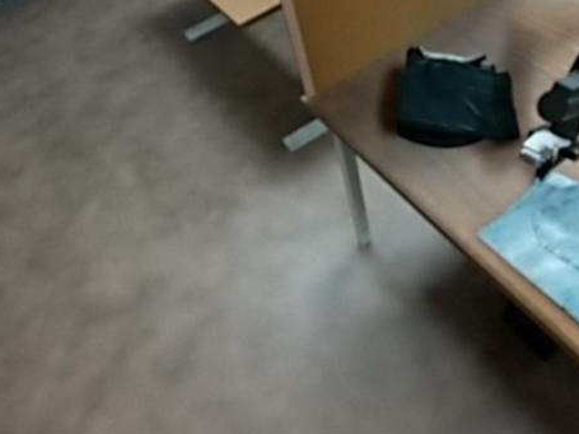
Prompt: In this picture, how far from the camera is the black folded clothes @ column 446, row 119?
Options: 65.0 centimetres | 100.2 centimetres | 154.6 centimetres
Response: 100.2 centimetres

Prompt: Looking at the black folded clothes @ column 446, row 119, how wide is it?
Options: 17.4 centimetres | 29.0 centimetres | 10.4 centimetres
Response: 29.0 centimetres

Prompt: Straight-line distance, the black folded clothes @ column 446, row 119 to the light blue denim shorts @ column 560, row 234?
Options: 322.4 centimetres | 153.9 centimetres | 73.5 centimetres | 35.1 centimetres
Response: 35.1 centimetres

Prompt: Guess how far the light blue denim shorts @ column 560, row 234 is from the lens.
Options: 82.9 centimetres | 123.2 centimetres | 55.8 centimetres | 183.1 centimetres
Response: 82.9 centimetres

